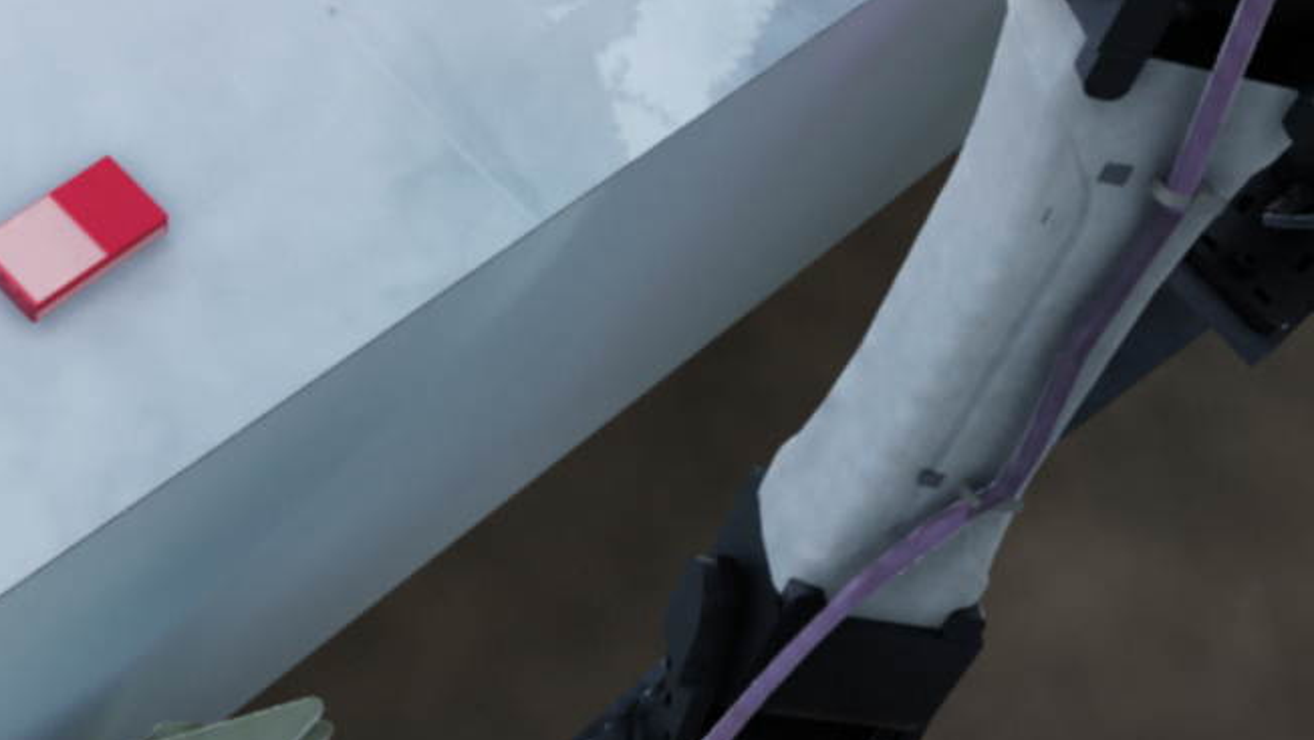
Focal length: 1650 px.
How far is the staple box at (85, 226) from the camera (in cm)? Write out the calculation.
True size ≈ 6.6 cm
Edge pixels: (8, 280), (141, 188)
Apparent size = sqrt((141 - 8)^2 + (280 - 188)^2) = 162 px
Depth = focal length * true size / apparent size = 1650 * 6.6 / 162 = 67.2 cm
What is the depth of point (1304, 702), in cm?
144.1
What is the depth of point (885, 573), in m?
0.46
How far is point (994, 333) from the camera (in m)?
0.41
